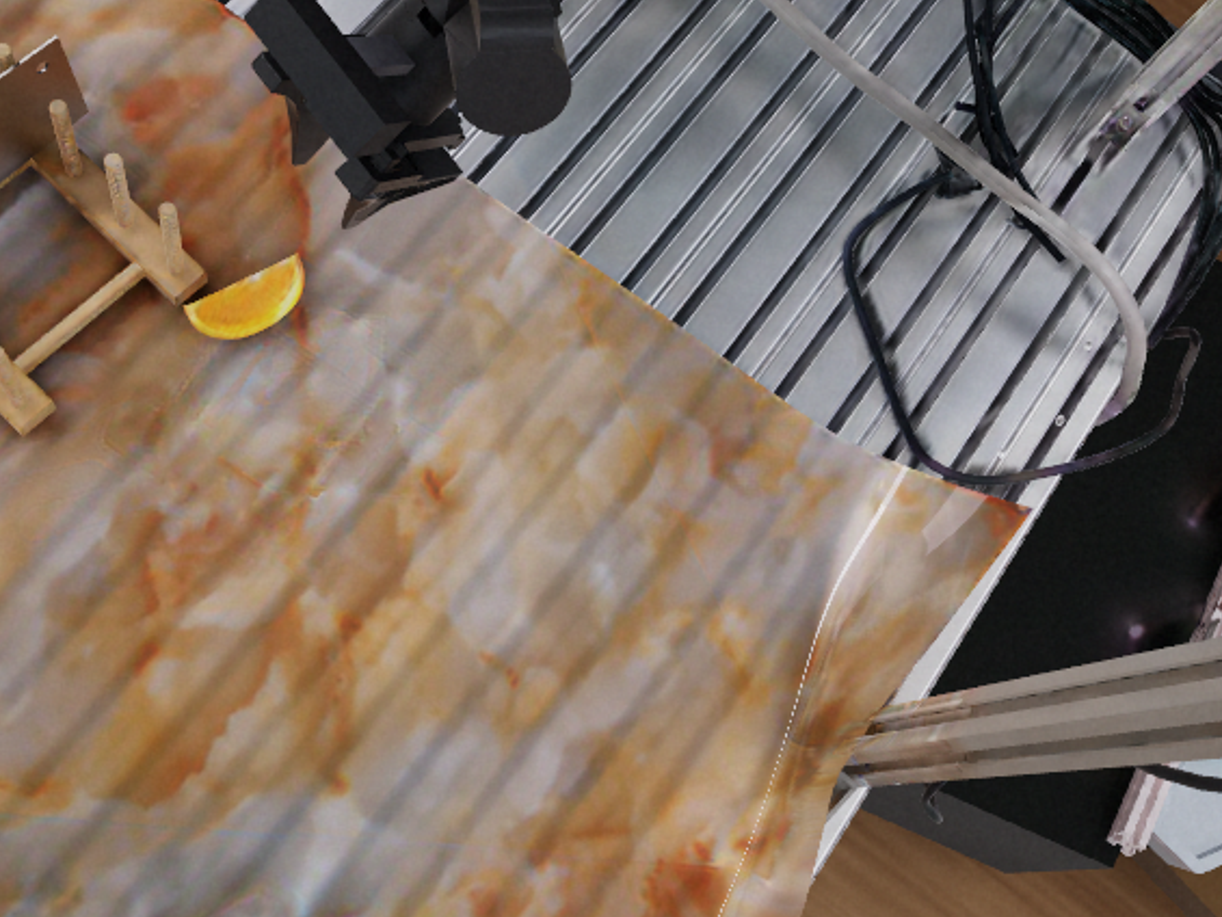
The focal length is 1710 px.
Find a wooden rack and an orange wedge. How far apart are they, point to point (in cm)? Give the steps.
Wooden rack: at (96, 197), depth ≈ 102.2 cm
Orange wedge: at (232, 306), depth ≈ 101.2 cm
Offset across the image ≈ 10.6 cm
Depth offset = 102.2 - 101.2 = 1.0 cm
Total distance = √(offset across the image² + depth offset²) = √(10.6² + 1.0²) = 10.6 cm
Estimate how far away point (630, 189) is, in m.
1.139
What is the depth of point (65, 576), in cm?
95.7
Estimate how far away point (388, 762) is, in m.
0.962
